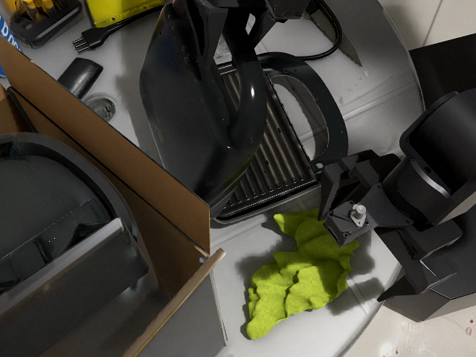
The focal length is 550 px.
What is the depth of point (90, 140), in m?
0.397
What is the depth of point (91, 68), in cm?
80.1
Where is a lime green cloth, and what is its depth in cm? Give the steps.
Pixel: (300, 271)
Opposite edges: (264, 265), (340, 293)
Span in the image = sqrt((340 - 264)^2 + (293 - 265)^2) = 81 px
Real span: about 9.1 cm
Distance = focal length * real span / span in the image = 550 * 9.1 / 81 = 61.8 cm
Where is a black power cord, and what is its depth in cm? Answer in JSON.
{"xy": [96, 41], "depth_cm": 81.7}
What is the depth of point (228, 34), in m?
0.528
